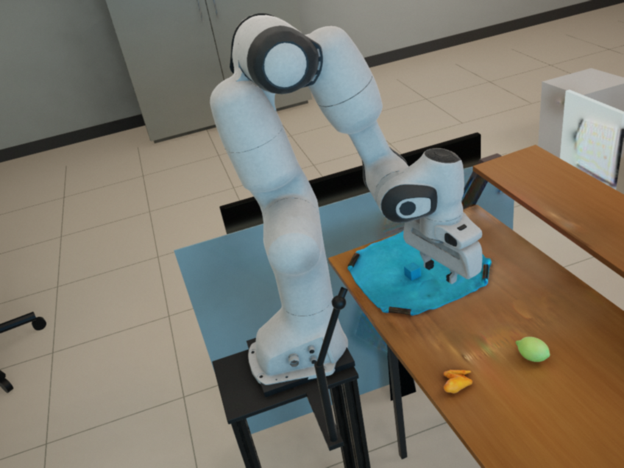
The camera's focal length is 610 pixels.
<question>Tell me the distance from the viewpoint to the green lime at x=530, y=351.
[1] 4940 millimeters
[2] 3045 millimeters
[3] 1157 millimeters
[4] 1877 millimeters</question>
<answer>[3] 1157 millimeters</answer>
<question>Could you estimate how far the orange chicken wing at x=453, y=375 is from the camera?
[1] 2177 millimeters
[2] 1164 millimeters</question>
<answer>[2] 1164 millimeters</answer>
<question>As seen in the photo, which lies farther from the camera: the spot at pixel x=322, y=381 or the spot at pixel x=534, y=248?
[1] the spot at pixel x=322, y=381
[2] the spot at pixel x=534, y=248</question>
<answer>[2] the spot at pixel x=534, y=248</answer>
